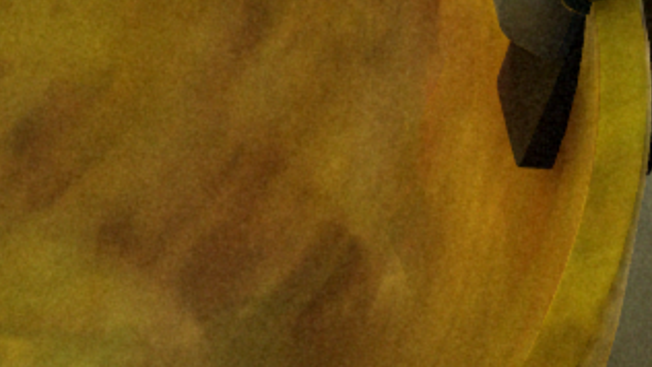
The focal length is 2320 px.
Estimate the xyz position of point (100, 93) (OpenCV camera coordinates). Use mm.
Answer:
(-48, -19, 489)

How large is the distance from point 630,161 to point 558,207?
49mm

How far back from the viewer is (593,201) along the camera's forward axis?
33.0cm

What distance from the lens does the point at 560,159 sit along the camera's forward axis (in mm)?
384

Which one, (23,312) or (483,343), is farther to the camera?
(23,312)

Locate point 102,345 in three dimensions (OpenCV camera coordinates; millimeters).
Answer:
(-46, 33, 480)

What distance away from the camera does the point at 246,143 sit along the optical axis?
0.473 meters

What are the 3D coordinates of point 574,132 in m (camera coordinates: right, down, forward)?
(0.040, -0.008, 0.375)

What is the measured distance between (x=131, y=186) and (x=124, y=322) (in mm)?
29

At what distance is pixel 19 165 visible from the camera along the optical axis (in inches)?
19.45

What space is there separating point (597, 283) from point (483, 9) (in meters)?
0.106

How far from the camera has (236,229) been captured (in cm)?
47.2

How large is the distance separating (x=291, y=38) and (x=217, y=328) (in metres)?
0.060

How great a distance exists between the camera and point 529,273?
393 millimetres

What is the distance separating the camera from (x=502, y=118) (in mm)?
412

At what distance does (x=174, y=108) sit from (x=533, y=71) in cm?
11.9

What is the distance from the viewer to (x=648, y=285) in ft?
1.697

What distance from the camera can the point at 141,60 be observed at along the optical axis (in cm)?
48.5
